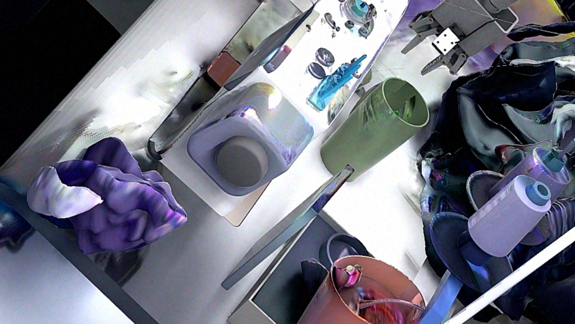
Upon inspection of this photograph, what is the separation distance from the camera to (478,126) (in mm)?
3317

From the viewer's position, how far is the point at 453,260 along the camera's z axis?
2759mm

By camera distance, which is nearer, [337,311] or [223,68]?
[337,311]

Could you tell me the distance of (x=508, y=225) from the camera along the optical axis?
2714mm

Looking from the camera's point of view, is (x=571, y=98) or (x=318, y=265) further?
(x=571, y=98)

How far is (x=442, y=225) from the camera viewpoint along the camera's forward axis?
2.80 metres

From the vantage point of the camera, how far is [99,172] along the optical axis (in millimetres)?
2706

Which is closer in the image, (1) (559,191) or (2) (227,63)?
(1) (559,191)

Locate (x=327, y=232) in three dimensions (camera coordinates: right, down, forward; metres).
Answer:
(0.059, 0.102, 3.079)

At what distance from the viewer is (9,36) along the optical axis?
12.003 feet

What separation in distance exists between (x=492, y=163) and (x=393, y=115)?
240 mm

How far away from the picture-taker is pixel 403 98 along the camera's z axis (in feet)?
10.56

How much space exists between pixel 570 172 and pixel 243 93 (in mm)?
613

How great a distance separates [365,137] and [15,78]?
79.9 cm

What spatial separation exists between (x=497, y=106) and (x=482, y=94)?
0.03m

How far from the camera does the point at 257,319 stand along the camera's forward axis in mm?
2889

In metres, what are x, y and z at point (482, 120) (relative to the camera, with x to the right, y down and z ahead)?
(0.308, -0.066, 3.330)
